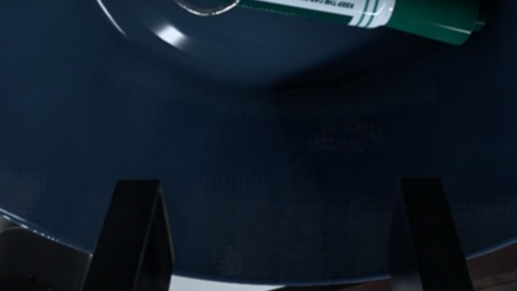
Tell me how much farther the gripper must advance to line up with pixel <483, 112>. In cm, please. Leave out the unit.
=> 6.7
Tell me how much farther the gripper must advance to line up with pixel <55, 258>. In cm, please. Leave out the unit.
=> 11.6
Tell me how much farther the gripper must advance to line up with pixel <432, 160>. In cm, please. Leave out the unit.
=> 6.6
How far apart sideways are the gripper tips and pixel <483, 112>, and in what direction in cm? Leave out the unit. Positive means right.
=> 5.9
Estimate how far pixel <432, 160> sits to the left or right of the gripper tips. In cm, please. Leave out the unit. Positive means right.
=> 4.6
Pixel <55, 258>, left of the hand or right of it?
=> left
